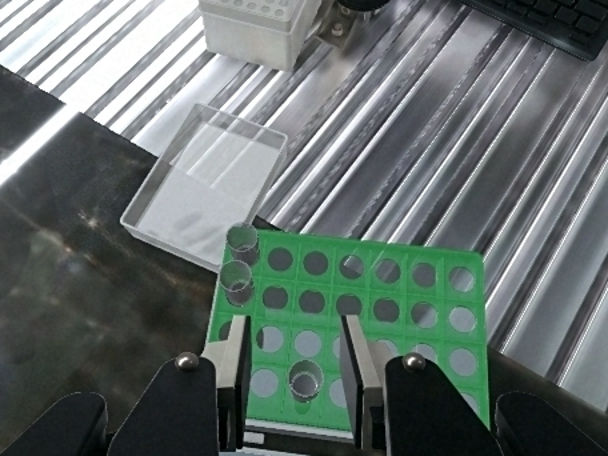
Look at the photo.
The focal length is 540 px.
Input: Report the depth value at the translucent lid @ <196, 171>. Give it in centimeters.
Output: 42.1 cm
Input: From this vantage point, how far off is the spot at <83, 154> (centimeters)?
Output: 42.7 cm
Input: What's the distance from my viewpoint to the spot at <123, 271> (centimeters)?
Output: 38.9 cm
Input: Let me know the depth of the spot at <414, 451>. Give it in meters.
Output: 0.090 m
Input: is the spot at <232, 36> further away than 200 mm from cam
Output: Yes
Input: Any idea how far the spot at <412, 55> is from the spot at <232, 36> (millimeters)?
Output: 158 mm
